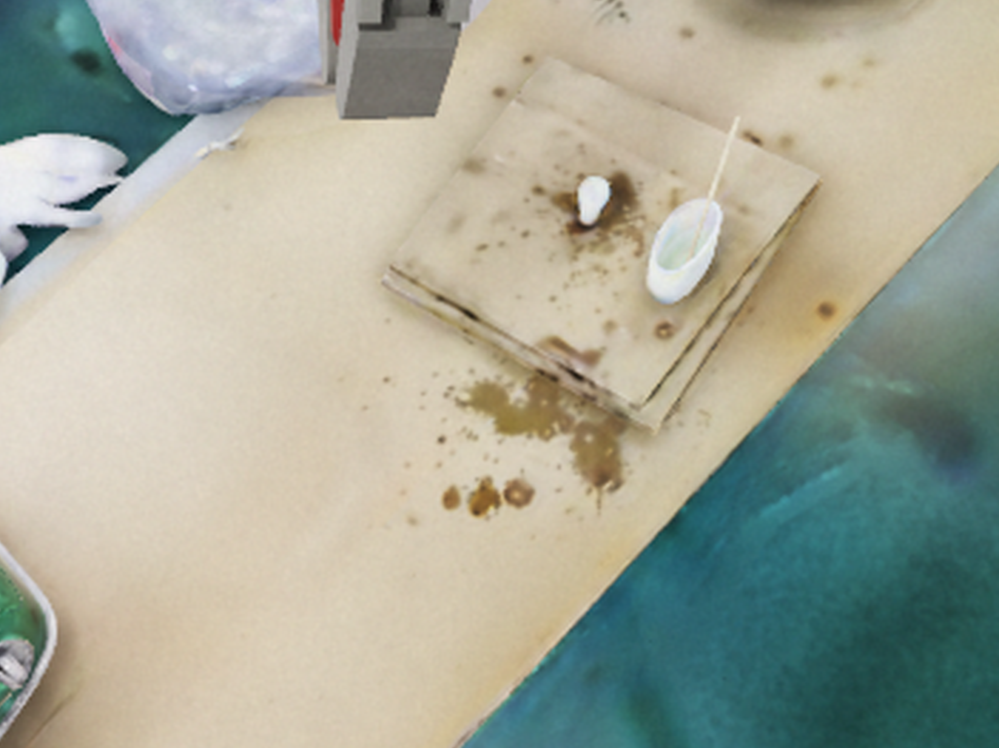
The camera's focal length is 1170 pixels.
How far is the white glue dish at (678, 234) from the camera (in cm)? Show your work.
Real size ≈ 5.0 cm
Opposite edges: (669, 304), (695, 199)
Apparent size = √((695 - 669)² + (304 - 199)²) = 108 px
Depth = focal length · real size / apparent size = 1170 · 5.0 / 108 = 54.2 cm
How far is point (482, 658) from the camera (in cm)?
50.1
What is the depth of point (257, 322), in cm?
59.7
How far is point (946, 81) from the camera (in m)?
0.603
